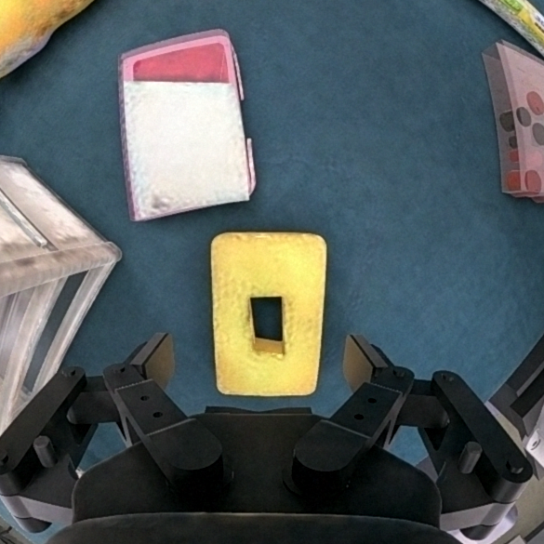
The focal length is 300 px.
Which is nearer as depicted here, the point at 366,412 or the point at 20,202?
the point at 366,412

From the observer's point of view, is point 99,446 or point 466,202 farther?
point 99,446

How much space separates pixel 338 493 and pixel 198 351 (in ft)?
0.604

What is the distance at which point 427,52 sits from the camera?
18.2cm

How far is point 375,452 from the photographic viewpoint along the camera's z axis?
6.1 centimetres

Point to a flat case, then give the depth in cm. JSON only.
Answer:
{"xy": [175, 173], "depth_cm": 17.4}

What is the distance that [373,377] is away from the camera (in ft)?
0.348

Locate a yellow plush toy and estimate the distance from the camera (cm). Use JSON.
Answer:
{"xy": [17, 44], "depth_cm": 12.6}

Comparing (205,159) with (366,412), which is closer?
(366,412)

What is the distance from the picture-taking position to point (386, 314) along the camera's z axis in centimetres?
21.7

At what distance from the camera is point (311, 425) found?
0.073 meters

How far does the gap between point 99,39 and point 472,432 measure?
0.329 m

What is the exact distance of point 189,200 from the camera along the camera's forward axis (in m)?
0.177

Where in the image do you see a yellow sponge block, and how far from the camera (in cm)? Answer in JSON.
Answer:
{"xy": [237, 357], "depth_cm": 19.3}

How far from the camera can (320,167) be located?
19.8 centimetres

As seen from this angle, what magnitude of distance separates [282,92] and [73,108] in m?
0.164

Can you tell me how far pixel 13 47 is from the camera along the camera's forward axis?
127 millimetres

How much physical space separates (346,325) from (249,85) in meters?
0.187

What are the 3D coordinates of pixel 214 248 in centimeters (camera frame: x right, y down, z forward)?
(-3.5, -1.4, 18.1)

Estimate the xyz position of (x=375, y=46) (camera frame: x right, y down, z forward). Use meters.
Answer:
(0.083, -0.176, 0.181)
